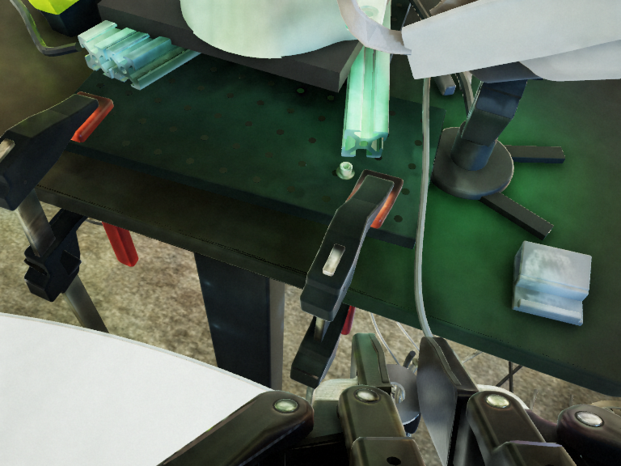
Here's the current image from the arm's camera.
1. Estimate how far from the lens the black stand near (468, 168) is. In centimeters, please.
around 40.2 cm
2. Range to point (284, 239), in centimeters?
around 37.3 cm
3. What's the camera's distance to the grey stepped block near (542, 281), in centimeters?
around 34.4 cm
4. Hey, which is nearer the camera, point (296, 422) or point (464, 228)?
point (296, 422)
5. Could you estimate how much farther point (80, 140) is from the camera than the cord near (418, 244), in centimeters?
around 5.6 cm
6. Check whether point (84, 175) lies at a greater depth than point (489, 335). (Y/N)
Y
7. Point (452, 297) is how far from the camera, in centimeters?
around 35.1 cm
